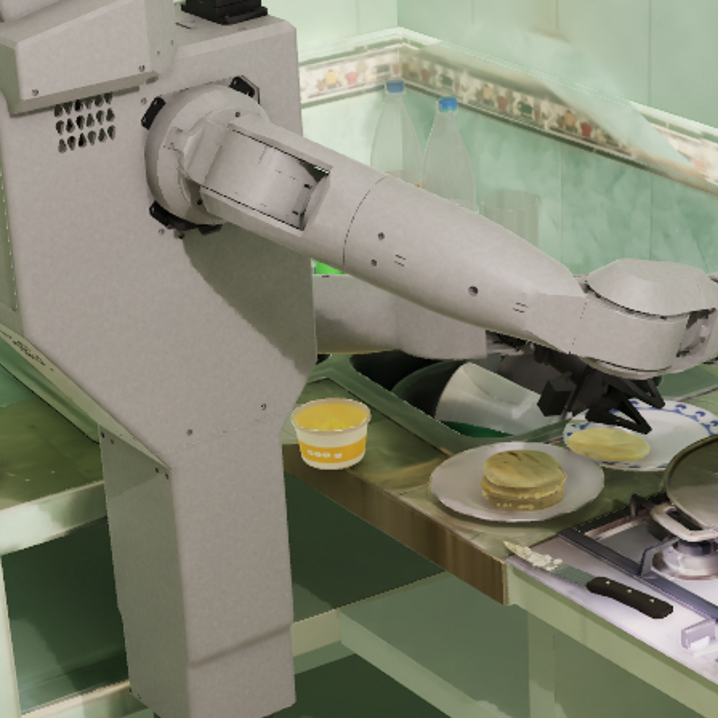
Is the gap between the camera and the round metal griddle located at (705, 471) smaller than 6 m? Answer yes or no. yes
How much distance separates the camera from point (60, 234)? 2.54 m
Find the real distance, not the image one, between point (60, 234) and the round metal griddle located at (705, 471). 0.89 m
